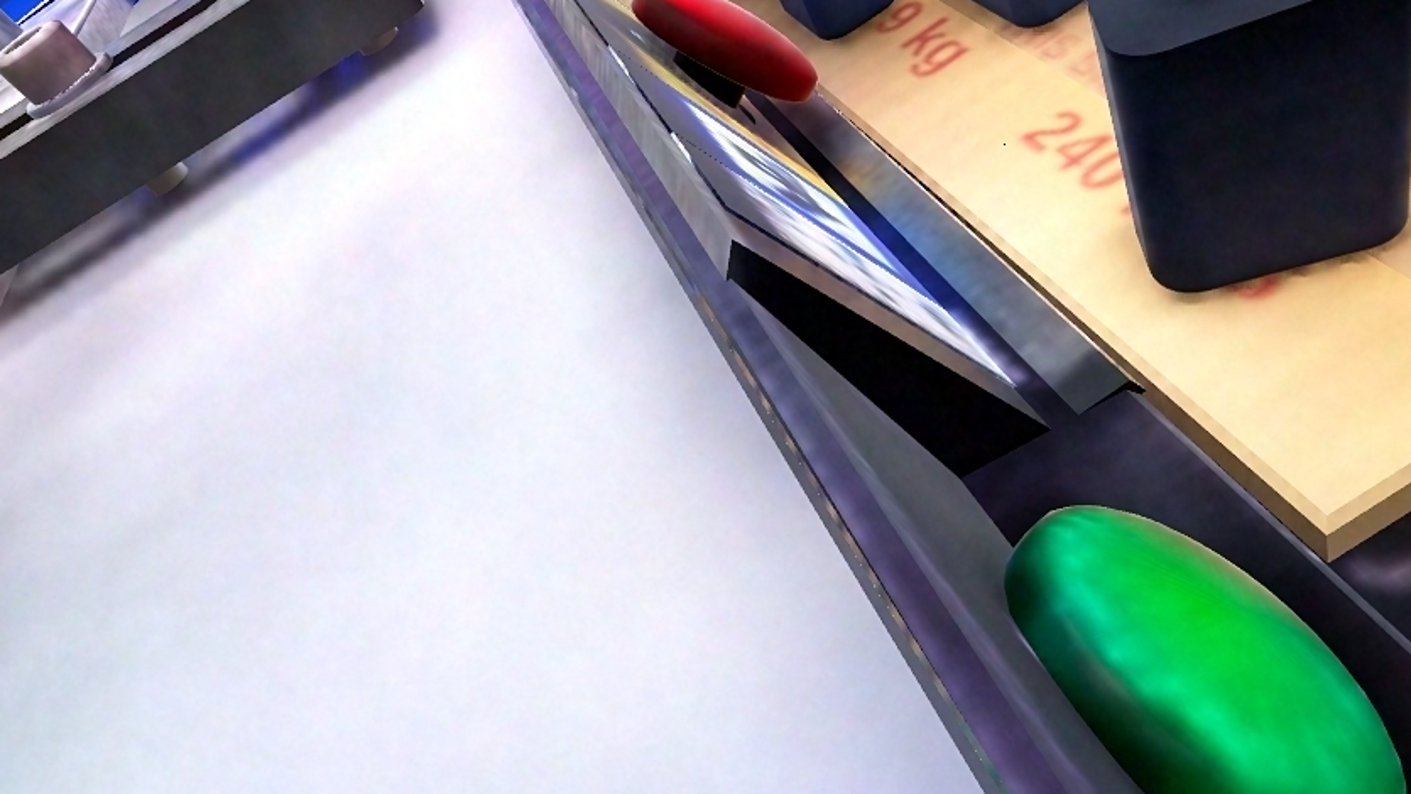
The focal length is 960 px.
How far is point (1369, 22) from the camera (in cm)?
11.8
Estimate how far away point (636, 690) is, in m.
0.062
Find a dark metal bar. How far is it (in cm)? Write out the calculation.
Pixel: (80, 120)
Edges: (58, 20), (147, 188)
Apparent size = √((147 - 58)² + (188 - 20)²) = 190 px
Real size ≈ 2.9 cm
Distance = focal length · real size / apparent size = 960 · 2.9 / 190 = 14.7 cm
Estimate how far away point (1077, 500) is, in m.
0.128
